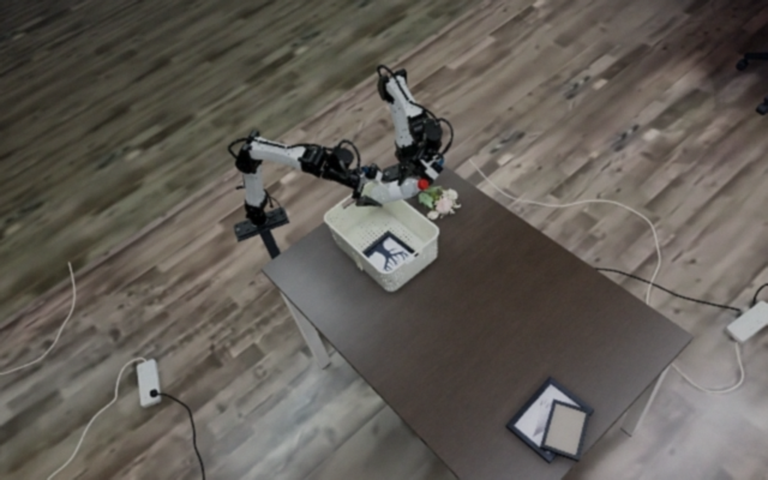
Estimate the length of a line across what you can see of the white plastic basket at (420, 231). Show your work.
Physical size ≈ 27.6 cm
Opposite edges: (353, 260), (412, 207)
Apparent size = √((412 - 353)² + (260 - 207)²) = 79 px
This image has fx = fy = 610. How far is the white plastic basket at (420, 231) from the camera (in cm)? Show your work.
Depth = focal length × physical size / apparent size = 610 × 27.6 / 79 = 213.1 cm
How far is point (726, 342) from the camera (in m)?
2.610
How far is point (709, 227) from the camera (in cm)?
296.9
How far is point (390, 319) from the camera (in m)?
2.041
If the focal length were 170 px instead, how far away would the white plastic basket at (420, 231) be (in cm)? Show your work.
Depth = focal length × physical size / apparent size = 170 × 27.6 / 79 = 59.4 cm
